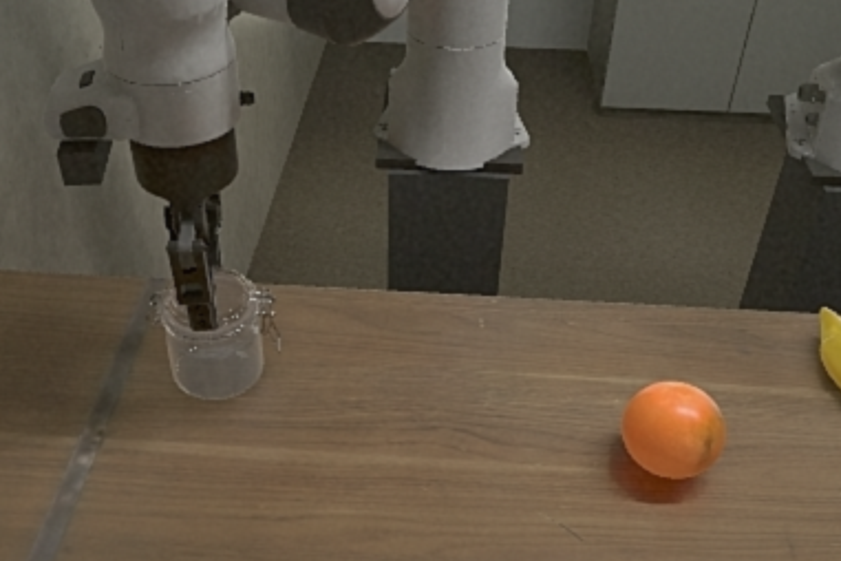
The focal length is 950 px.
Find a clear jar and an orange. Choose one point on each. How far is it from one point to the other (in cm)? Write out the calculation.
Clear jar: pixel (241, 347), depth ~ 78.0 cm
Orange: pixel (672, 431), depth ~ 70.1 cm
Difference in the image plane ~ 33.6 cm
Depth difference = 78.0 - 70.1 = 7.9 cm
Straight-line distance = sqrt(difference in the image plane**2 + depth difference**2) = sqrt(33.6**2 + 7.9**2) = 34.5 cm
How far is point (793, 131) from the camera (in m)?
1.156
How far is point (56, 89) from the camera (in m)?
0.650
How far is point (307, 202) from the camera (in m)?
2.642
